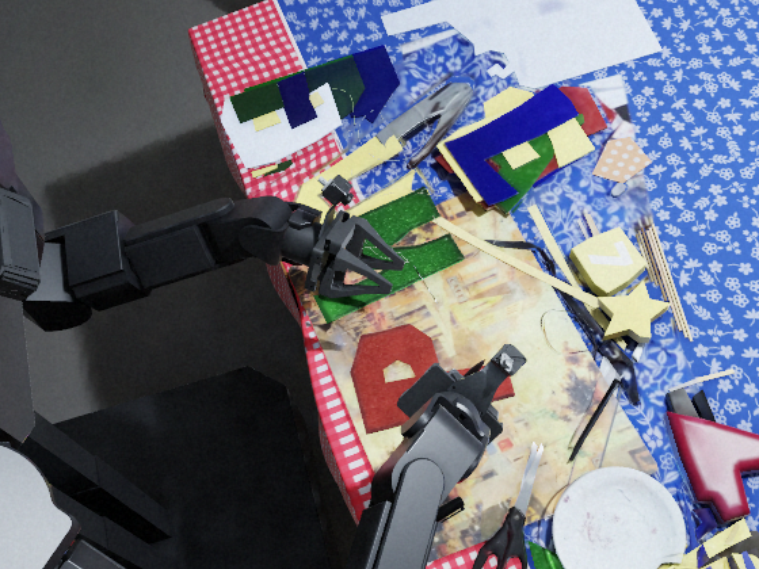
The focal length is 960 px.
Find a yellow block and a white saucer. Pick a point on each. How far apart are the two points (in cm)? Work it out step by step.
Yellow block: pixel (610, 252), depth ~ 126.4 cm
White saucer: pixel (594, 518), depth ~ 113.2 cm
Offset in the image plane ~ 32.4 cm
Depth offset = 126.4 - 113.2 = 13.2 cm
Total distance = sqrt(offset in the image plane**2 + depth offset**2) = sqrt(32.4**2 + 13.2**2) = 35.0 cm
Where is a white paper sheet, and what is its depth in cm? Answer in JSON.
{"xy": [578, 39], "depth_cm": 145.2}
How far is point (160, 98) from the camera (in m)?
2.470
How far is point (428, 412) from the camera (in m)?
0.938
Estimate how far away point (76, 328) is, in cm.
220.1
